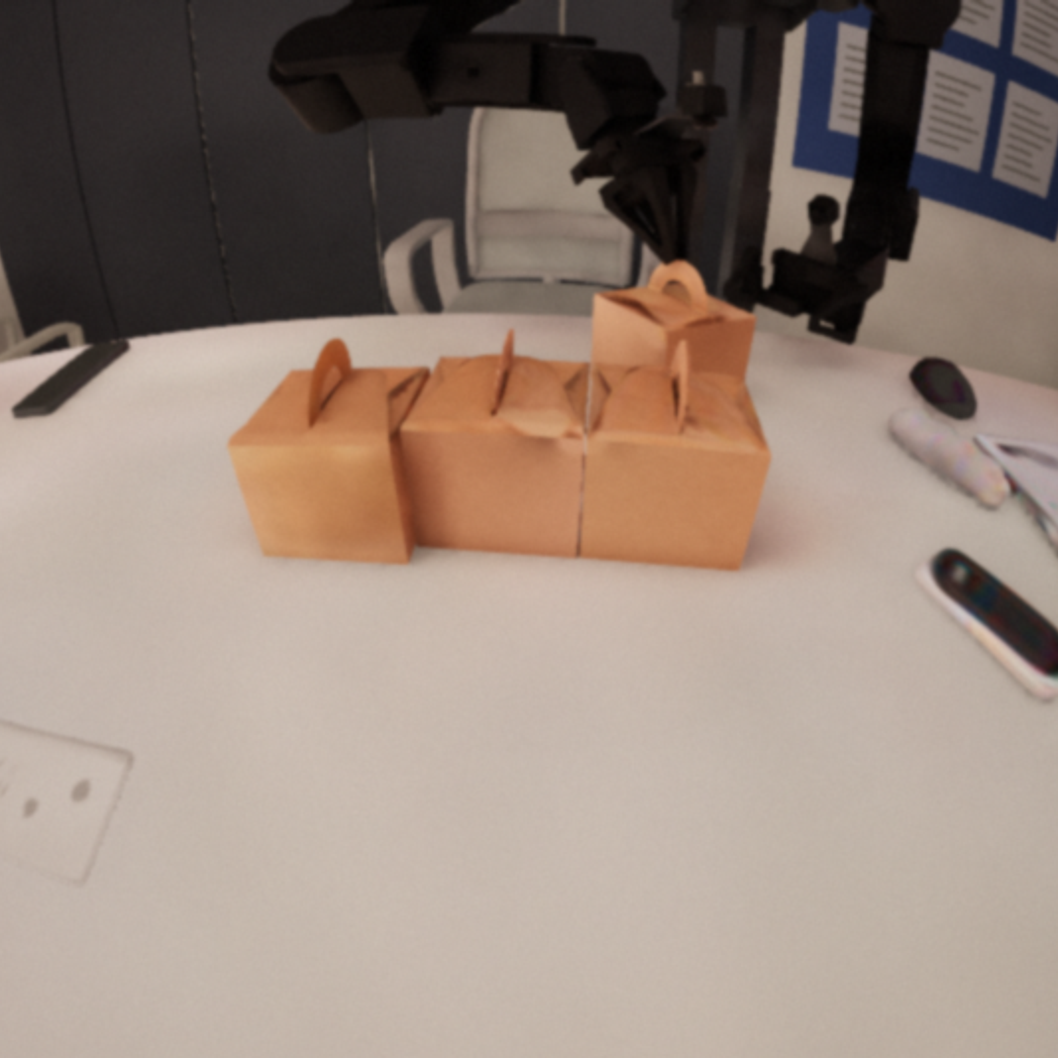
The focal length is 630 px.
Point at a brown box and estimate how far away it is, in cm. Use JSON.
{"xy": [500, 436], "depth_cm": 31.4}
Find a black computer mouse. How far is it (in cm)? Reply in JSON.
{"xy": [959, 395], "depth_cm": 51.3}
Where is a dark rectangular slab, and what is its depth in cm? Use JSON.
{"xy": [86, 369], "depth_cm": 59.6}
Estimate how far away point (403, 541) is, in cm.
35.0
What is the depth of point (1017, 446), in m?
0.46
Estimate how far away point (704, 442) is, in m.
0.31
